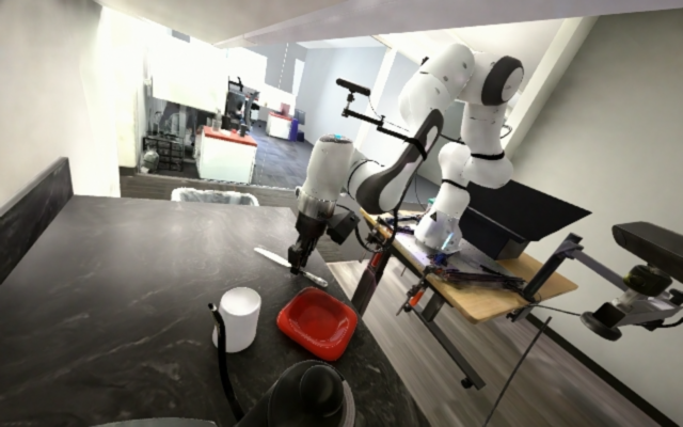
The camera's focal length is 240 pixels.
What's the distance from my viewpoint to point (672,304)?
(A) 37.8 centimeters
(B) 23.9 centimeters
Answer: (A)
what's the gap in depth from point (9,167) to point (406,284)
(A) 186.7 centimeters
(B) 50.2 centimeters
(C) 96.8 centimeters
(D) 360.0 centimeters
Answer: (A)
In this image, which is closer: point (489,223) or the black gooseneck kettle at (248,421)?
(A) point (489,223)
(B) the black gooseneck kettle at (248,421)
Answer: (B)
